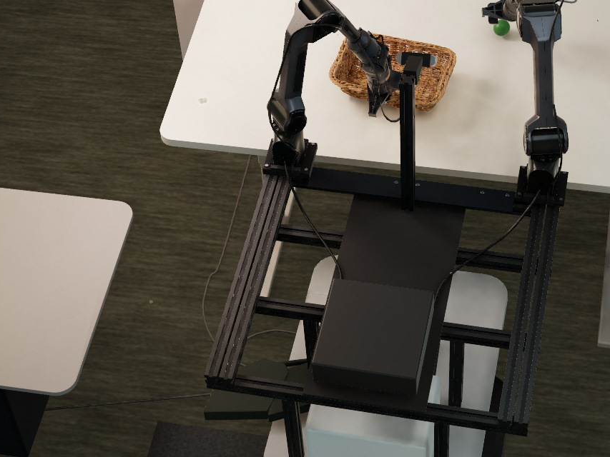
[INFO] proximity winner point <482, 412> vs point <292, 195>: point <482, 412>
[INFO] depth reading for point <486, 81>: 3.96 m
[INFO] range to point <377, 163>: 3.81 m
